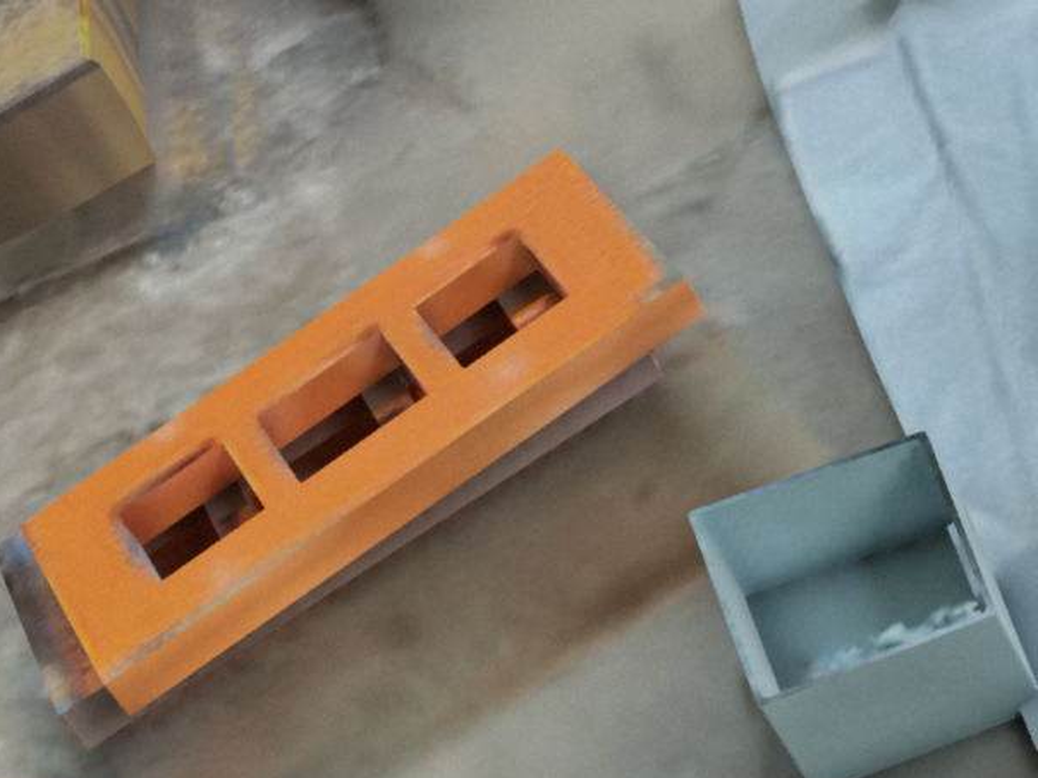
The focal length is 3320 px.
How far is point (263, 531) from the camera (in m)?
0.86
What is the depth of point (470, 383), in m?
0.86
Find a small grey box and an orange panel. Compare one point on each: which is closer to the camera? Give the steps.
Small grey box: at (887, 617), depth ≈ 79.0 cm
Orange panel: at (549, 220), depth ≈ 89.2 cm
Compare the depths: 79.0 < 89.2
Answer: small grey box
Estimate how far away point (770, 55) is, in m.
0.97
